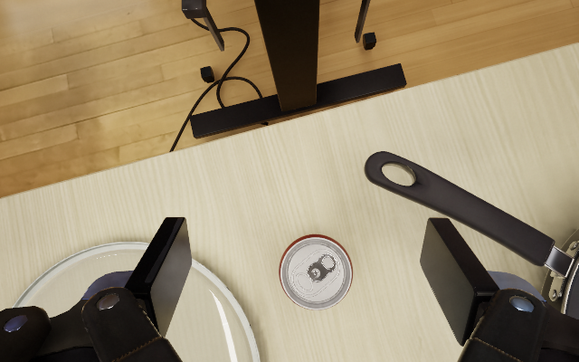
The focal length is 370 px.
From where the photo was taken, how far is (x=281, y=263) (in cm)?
27.6

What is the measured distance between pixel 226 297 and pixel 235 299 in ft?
0.04

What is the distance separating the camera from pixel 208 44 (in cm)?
118.9

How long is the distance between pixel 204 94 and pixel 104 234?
2.748ft

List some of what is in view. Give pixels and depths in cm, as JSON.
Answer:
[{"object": "soda can", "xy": [321, 263], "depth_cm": 27.6}, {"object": "black frying pan", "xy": [536, 242], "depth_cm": 29.4}]

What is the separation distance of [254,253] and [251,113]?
72.2 centimetres

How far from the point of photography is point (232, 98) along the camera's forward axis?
1156 mm

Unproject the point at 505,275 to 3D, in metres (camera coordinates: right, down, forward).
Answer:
(0.061, 0.027, 0.104)

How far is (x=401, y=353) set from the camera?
359 millimetres

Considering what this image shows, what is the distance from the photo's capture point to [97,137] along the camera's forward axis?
1.17 meters

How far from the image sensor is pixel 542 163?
0.38 meters

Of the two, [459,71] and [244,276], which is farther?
[459,71]

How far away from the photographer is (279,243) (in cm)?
38.0

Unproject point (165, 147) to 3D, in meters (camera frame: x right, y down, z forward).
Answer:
(-0.390, -0.106, 1.146)

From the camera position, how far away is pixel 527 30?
1129mm

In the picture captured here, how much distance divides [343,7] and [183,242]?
1.22 metres

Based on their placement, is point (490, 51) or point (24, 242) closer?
point (24, 242)
